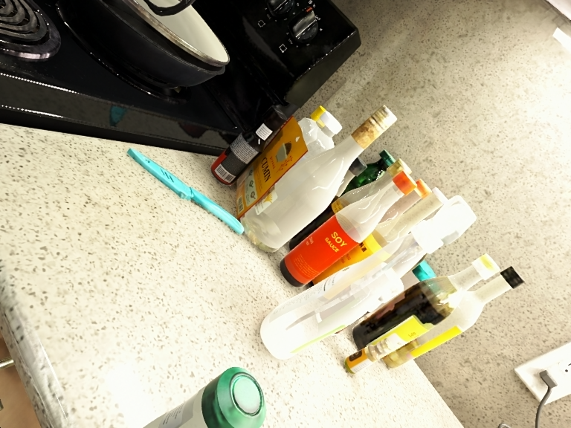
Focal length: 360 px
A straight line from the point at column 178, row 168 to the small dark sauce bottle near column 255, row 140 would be 13 cm long.
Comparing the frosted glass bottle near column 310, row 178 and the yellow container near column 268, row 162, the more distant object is the yellow container.
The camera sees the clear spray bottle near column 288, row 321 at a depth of 41 cm.
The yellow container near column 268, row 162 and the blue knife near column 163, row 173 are 18 cm apart.
